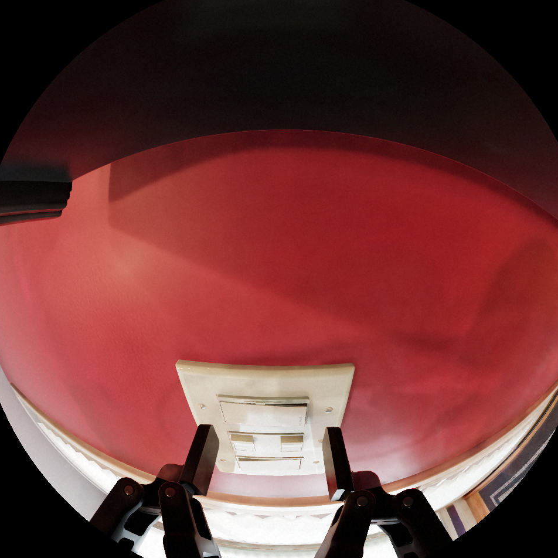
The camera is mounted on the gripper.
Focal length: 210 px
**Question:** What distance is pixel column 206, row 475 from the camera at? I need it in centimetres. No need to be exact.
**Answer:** 7cm.

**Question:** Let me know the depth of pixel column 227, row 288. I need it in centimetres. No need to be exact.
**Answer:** 12cm.

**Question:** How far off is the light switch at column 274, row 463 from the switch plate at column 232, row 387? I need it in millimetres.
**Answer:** 114mm.

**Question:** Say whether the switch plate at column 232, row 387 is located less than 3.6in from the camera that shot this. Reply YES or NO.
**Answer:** NO.

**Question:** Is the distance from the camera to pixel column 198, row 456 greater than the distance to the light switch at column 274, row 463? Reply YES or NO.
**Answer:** NO.

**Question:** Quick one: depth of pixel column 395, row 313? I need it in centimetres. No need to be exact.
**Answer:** 12cm.

